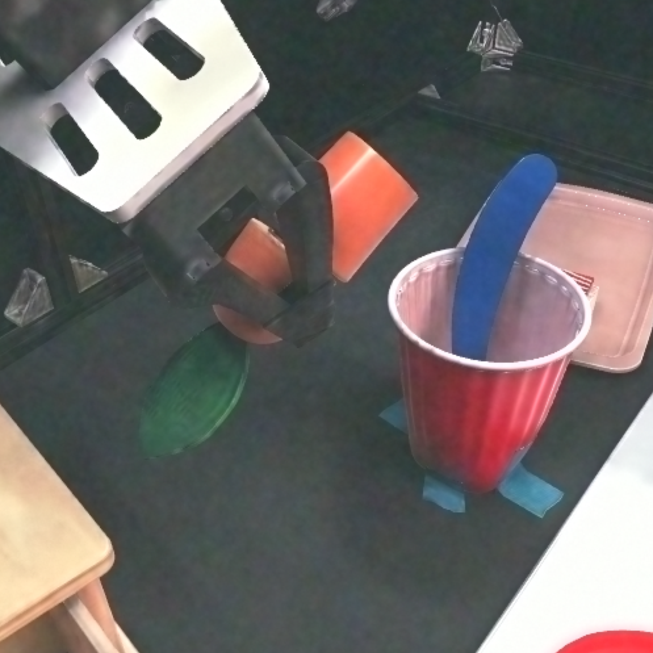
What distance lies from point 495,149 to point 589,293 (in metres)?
0.263

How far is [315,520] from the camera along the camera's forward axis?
431mm

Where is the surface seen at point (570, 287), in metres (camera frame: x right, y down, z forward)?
(0.125, -0.020, 0.411)

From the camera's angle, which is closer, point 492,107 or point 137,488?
point 137,488

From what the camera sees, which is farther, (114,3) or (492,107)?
(492,107)

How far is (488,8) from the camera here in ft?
2.907

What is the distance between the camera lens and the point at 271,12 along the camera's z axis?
0.636 meters

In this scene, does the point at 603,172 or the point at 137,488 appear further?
the point at 603,172

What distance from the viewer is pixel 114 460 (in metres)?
0.465

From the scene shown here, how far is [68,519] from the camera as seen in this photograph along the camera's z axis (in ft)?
0.982

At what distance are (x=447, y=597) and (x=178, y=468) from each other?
0.168 meters

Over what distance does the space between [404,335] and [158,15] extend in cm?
23.1

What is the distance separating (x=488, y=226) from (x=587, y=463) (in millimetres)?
152

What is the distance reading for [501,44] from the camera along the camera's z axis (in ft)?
2.956

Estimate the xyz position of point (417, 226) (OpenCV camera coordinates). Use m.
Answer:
(0.074, -0.081, 0.657)

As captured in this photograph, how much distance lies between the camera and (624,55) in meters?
0.872

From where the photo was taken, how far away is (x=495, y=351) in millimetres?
465
